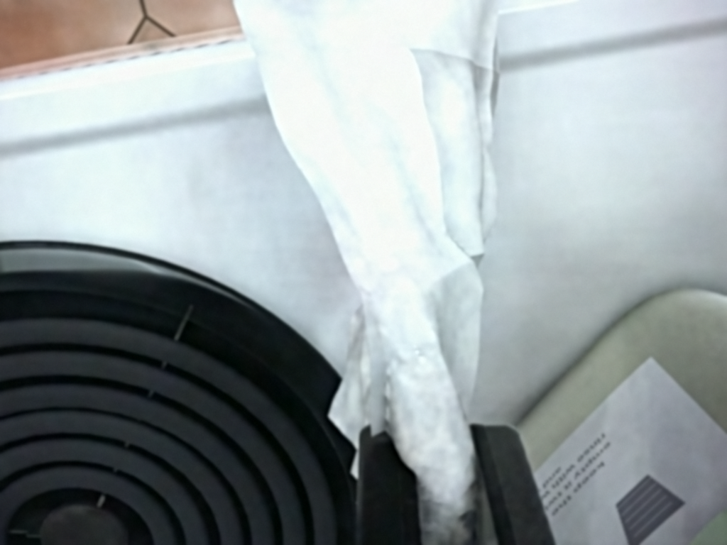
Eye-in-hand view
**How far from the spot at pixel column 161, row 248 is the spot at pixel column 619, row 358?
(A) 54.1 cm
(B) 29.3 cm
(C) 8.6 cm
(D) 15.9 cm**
(D)

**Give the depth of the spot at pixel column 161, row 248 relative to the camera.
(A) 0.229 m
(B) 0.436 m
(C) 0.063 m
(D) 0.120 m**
(A)

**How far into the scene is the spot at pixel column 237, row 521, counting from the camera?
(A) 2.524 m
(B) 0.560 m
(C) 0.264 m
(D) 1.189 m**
(C)

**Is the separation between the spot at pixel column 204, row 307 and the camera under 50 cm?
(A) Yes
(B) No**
(A)

